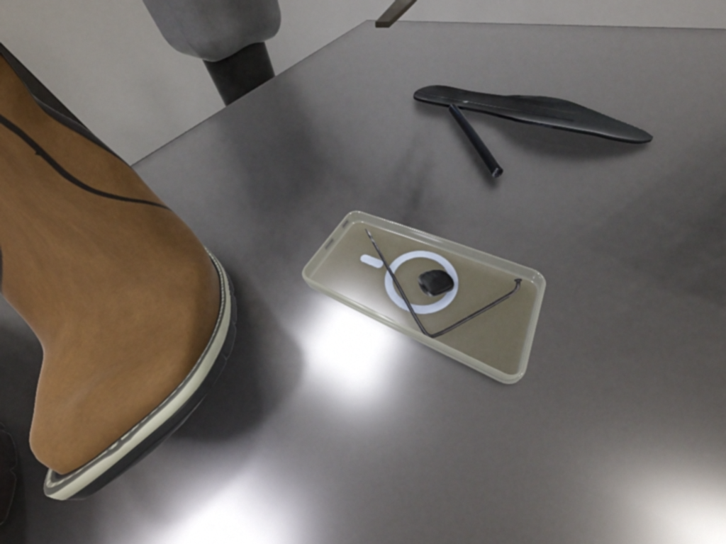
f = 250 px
What's the distance between the brown shoe seen at (135,363) and the black round rod seen at (488,156)?
A. 521 mm
B. 874 mm
C. 311 mm
C. 311 mm
From the camera's viewpoint, is the phone case seen at (330,272) closer in than the black round rod seen at (488,156)?
A. No
B. Yes
B. Yes
I want to know how far the phone case seen at (330,272) is from the dark insole seen at (611,127).
A. 73 mm
B. 340 mm
C. 157 mm
B. 340 mm
Length of the straight line joining the spot at pixel (439,88) and the spot at pixel (114,184)?
A. 92 mm
B. 190 mm
C. 395 mm
C. 395 mm
How far is the spot at pixel (85,427) from the spot at pixel (199,37)?
A. 258 mm
B. 1231 mm
C. 118 mm
D. 563 mm
D. 563 mm
distance from camera to the spot at pixel (81,144)?
A. 308 mm
B. 595 mm
C. 160 mm
C. 160 mm
hey which is further back, the brown shoe seen at (135,363) or the dark insole seen at (611,127)
A. the dark insole
B. the brown shoe
A. the dark insole
